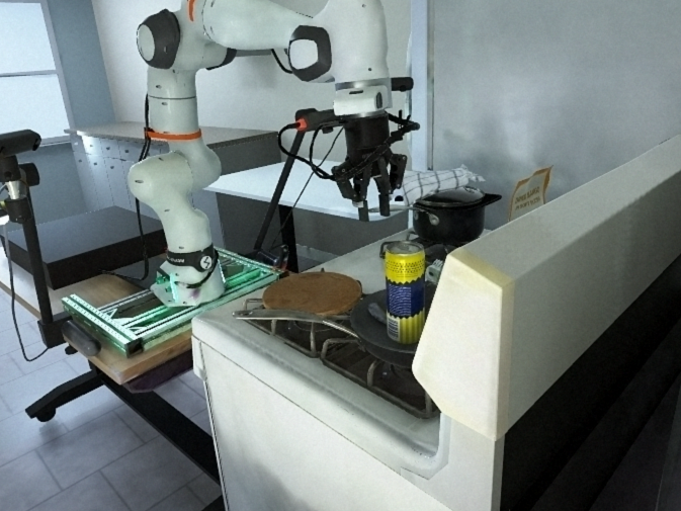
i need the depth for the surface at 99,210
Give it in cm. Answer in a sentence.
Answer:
The distance between the camera and the surface at 99,210 comes out to 204.3 centimetres.
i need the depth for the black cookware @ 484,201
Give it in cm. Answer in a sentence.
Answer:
The distance between the camera and the black cookware @ 484,201 comes out to 113.0 centimetres.
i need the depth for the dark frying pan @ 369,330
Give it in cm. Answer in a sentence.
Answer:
The distance between the camera and the dark frying pan @ 369,330 comes out to 79.3 centimetres.
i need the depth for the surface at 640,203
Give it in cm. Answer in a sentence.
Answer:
The distance between the camera and the surface at 640,203 comes out to 65.0 centimetres.
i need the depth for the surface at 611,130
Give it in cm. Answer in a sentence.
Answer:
The distance between the camera and the surface at 611,130 comes out to 105.4 centimetres.
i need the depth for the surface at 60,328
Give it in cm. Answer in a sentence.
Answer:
The distance between the camera and the surface at 60,328 comes out to 131.0 centimetres.
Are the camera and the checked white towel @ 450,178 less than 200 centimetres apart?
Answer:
Yes
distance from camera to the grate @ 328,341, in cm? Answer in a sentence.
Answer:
The image puts the grate @ 328,341 at a depth of 79.1 centimetres.
